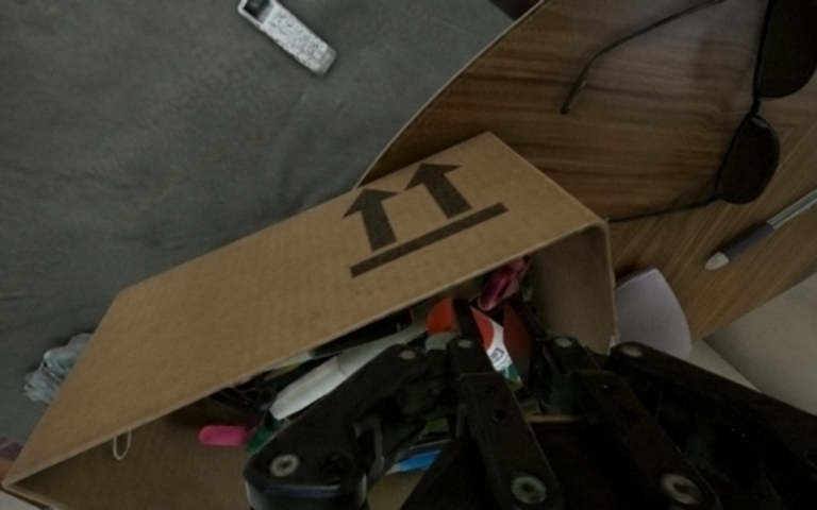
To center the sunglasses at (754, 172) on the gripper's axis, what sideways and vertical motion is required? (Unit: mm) It's 199 mm right and 54 mm up.
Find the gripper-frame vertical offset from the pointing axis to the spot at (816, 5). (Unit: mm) Move 140 mm up.
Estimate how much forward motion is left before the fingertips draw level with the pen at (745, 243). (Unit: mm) 162 mm.
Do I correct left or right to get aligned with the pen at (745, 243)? Easy: right.
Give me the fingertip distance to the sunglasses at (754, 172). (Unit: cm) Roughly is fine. Looks like 23 cm.
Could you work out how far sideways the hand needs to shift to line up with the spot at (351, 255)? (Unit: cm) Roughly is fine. Looks like 6 cm left.
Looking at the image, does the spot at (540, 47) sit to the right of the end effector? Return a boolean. true
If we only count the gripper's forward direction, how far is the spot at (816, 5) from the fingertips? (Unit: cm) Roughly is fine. 7 cm along the approach axis.
